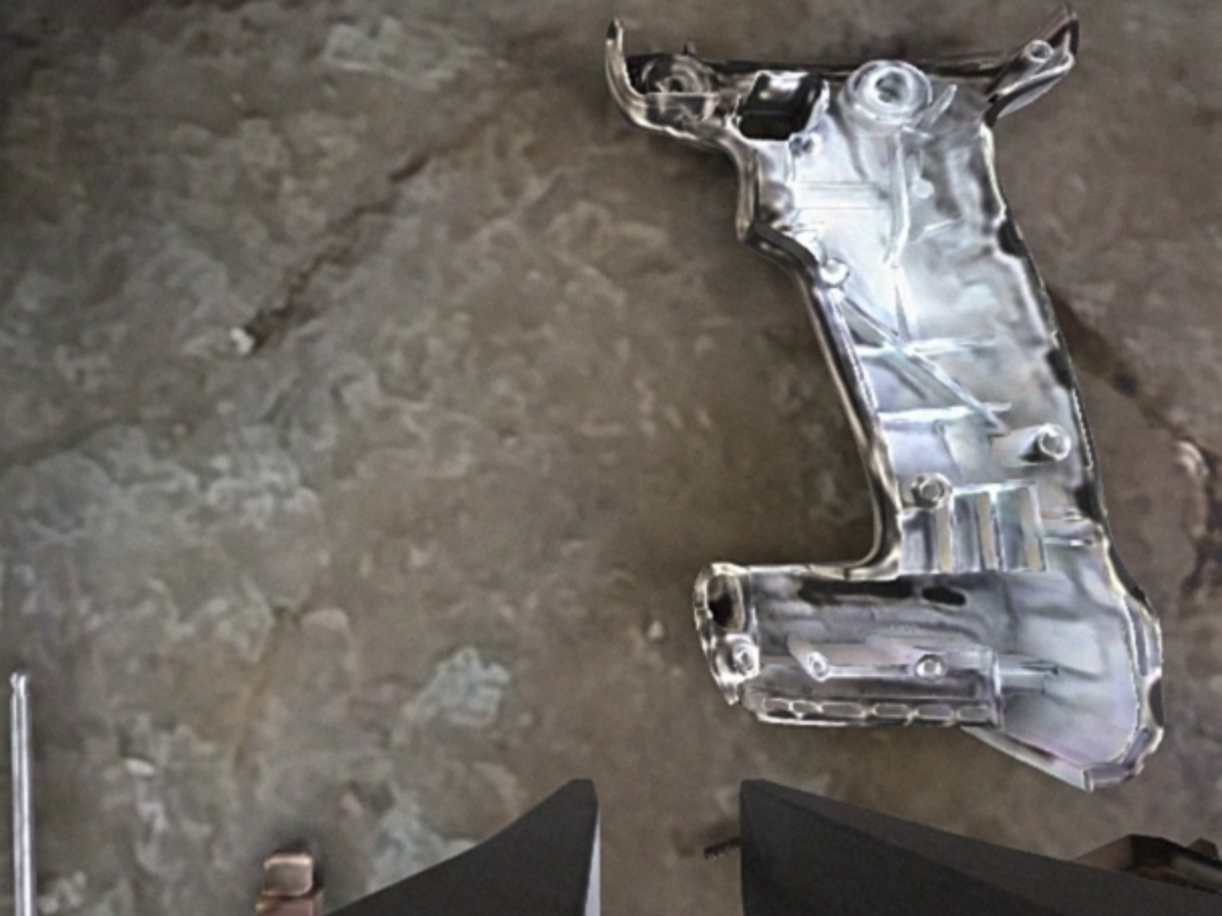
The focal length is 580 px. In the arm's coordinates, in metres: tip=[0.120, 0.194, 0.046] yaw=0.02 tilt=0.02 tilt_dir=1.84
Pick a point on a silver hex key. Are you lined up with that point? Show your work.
Silver hex key: at (27, 858)
Where the gripper would land: (623, 658)
Gap right in the image: about -0.127 m
Gap up in the image: about -0.039 m
Image right, in the arm's axes = (cos(yaw), sin(yaw)) = (cos(0.02), sin(0.02)) = (1.000, 0.020)
Image up, in the arm's axes = (-sin(yaw), cos(yaw)) = (-0.020, 1.000)
Move = gap right * image right + gap up * image up = -0.127 * (1.000, 0.020) + (-0.039) * (-0.020, 1.000) = (-0.126, -0.042) m
Target = tip + move = (0.120, 0.194) + (-0.126, -0.042) = (-0.006, 0.152) m
Distance to move = sqrt((-0.126)^2 + (-0.042)^2) = 0.133 m
Lined up (within 0.02 m)? 0.133 >= 0.02, so no
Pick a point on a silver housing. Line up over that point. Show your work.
Silver housing: at (1061, 689)
Where the gripper would land: (623, 658)
Gap right in the image: about 0.083 m
Gap up in the image: about -0.001 m
Image right, in the arm's axes = (cos(yaw), sin(yaw)) = (cos(0.02), sin(0.02)) = (1.000, 0.020)
Image up, in the arm's axes = (-sin(yaw), cos(yaw)) = (-0.020, 1.000)
Move = gap right * image right + gap up * image up = 0.083 * (1.000, 0.020) + (-0.001) * (-0.020, 1.000) = (0.083, 0.001) m
Target = tip + move = (0.120, 0.194) + (0.083, 0.001) = (0.203, 0.195) m
Distance to move = sqrt(0.083^2 + 0.001^2) = 0.083 m
Lined up to begin with (within 0.02 m)? 0.083 >= 0.02, so no
